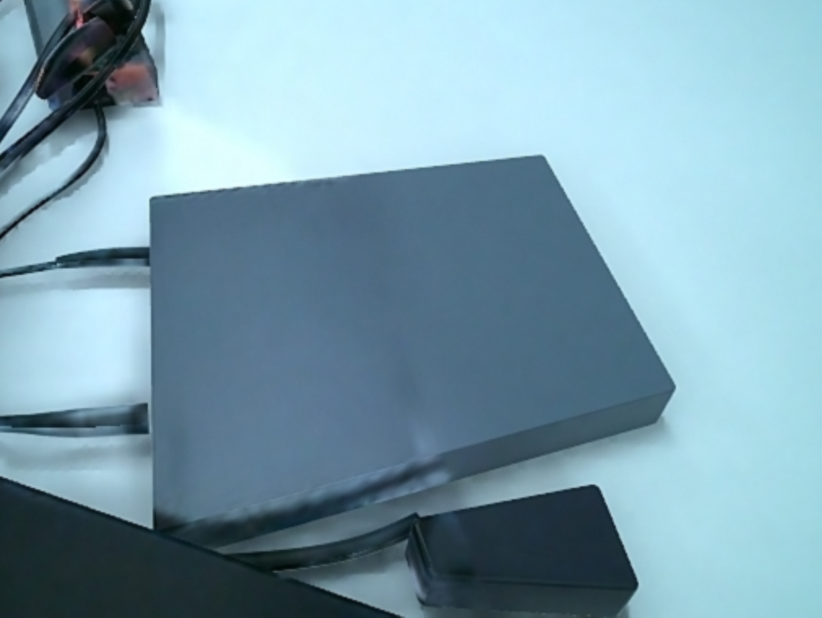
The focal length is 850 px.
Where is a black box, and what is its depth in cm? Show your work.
Location: (582, 557)
Edges: (414, 586), (623, 546)
Span in pixels = sqrt((623 - 414)^2 + (586 - 546)^2) = 213 px
Real span: about 6.0 cm
Depth = focal length * real span / span in pixels = 850 * 6.0 / 213 = 23.9 cm
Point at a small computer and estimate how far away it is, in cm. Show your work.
Location: (528, 332)
Edges: (151, 376), (639, 323)
Span in pixels = sqrt((639 - 151)^2 + (376 - 323)^2) = 491 px
Real span: about 17.1 cm
Depth = focal length * real span / span in pixels = 850 * 17.1 / 491 = 29.6 cm
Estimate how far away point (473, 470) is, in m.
0.273
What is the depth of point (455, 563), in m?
0.233
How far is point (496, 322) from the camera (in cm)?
29.7
